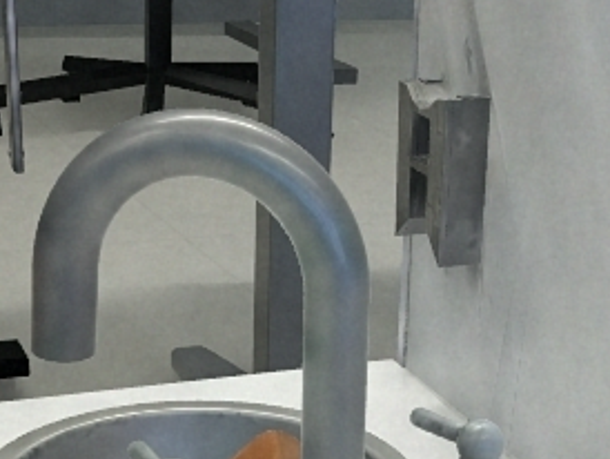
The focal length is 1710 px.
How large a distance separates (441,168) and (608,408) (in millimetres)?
126

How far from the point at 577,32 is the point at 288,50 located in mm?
1005

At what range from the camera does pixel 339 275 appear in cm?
49.0

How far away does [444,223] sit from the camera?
68.2 cm

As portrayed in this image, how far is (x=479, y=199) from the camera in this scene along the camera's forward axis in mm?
684

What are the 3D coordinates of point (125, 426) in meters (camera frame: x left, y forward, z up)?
(0.073, 0.703, -0.080)

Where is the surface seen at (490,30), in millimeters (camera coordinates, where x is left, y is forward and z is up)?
(-72, 669, 78)

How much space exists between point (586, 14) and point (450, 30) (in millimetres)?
111

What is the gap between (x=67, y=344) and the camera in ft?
1.68

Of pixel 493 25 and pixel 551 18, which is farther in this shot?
pixel 493 25

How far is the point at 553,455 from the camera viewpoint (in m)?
0.65

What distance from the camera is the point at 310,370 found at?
502 mm

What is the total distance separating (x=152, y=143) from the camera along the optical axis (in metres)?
0.49

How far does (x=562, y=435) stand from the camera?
0.64 meters

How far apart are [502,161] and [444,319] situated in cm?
9.2
